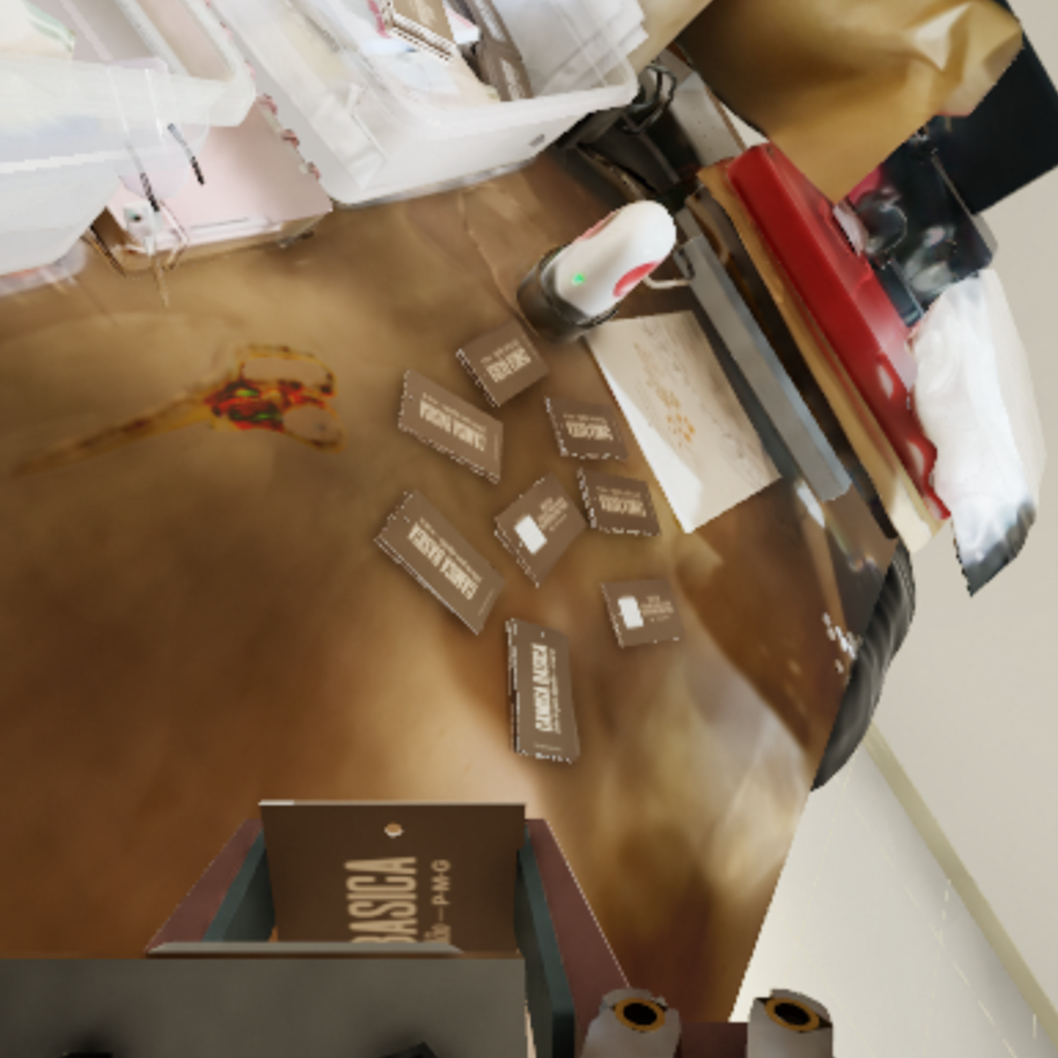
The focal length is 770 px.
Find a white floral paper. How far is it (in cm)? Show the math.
Pixel: (652, 372)
Edges: (633, 318), (733, 505)
Size in pixels = sqrt((733 - 633)^2 + (505 - 318)^2) = 212 px
True size ≈ 21.0 cm
Distance = focal length * true size / size in pixels = 770 * 21.0 / 212 = 76.3 cm
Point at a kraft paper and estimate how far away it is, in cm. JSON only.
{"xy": [820, 26], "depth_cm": 71.9}
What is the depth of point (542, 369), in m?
0.624
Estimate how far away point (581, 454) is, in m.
0.624
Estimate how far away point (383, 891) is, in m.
0.154
